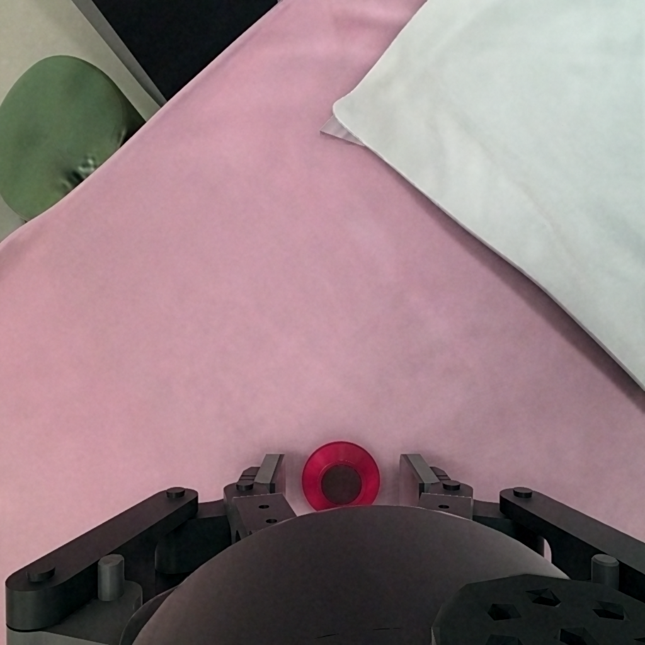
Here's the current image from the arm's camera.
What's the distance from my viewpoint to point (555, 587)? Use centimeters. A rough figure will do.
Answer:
Estimated at 2 centimeters.
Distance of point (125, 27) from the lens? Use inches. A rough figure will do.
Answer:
Roughly 15 inches from the viewpoint.
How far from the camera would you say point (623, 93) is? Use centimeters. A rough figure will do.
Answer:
Close to 20 centimeters.
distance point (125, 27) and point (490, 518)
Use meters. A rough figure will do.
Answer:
Somewhere around 0.40 meters.
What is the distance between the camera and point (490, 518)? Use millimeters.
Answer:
Maybe 149 millimeters.
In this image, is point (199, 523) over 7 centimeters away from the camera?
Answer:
yes
